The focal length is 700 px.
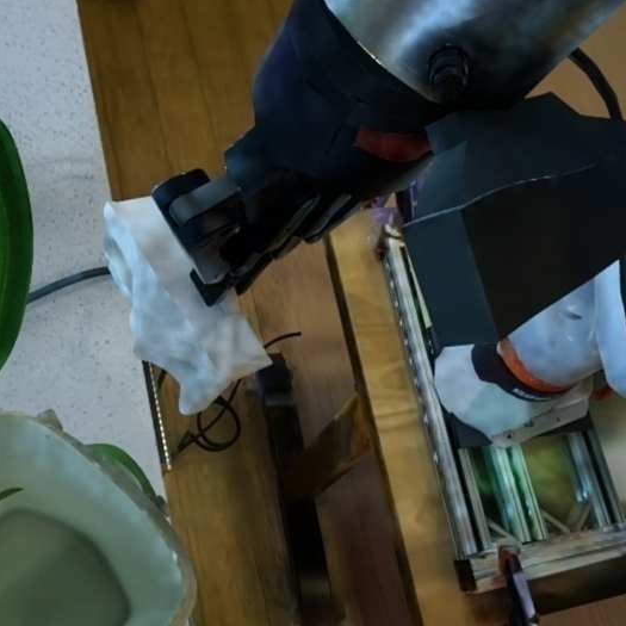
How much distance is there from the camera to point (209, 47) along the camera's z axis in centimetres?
207.1

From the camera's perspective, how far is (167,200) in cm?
26.1

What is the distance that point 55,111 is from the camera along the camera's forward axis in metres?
0.777

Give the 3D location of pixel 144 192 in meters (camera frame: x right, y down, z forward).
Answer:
(-0.434, -0.307, 1.819)

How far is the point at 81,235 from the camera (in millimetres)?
726

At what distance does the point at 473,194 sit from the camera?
7.44 inches

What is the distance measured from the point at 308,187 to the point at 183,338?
137 mm

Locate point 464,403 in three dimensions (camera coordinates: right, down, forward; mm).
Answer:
(191, 115, 878)

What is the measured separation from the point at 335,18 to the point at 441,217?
0.075 metres

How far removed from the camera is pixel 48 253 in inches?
27.86

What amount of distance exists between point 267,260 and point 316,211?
0.157 ft

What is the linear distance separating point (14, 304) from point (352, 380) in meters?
1.399

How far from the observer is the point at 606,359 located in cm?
60.5

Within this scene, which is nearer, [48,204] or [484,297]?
[484,297]

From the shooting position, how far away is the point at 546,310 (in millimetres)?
719

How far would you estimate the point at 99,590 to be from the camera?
0.588m

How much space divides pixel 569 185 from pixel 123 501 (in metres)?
0.336

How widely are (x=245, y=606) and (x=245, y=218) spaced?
135.2 cm

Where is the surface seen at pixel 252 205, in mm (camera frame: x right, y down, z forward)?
(-24, -41, 273)
